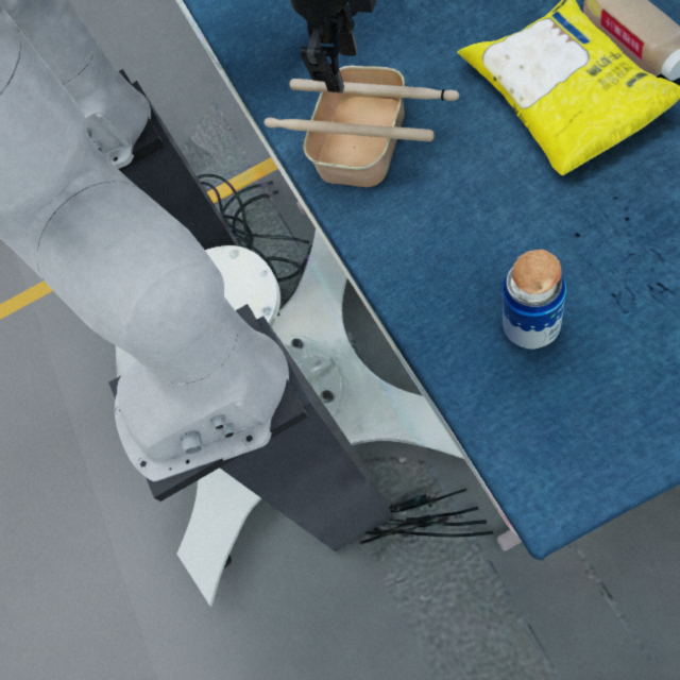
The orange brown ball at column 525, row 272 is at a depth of 29.4 in.
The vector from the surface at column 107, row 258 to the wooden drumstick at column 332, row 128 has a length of 20.3 in.
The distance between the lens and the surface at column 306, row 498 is 46.4 in.
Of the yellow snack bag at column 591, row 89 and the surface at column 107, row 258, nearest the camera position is the surface at column 107, row 258.
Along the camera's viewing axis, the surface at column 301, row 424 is 37.0 in out.
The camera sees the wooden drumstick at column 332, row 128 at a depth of 38.6 in.
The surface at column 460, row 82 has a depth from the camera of 41.4 in.
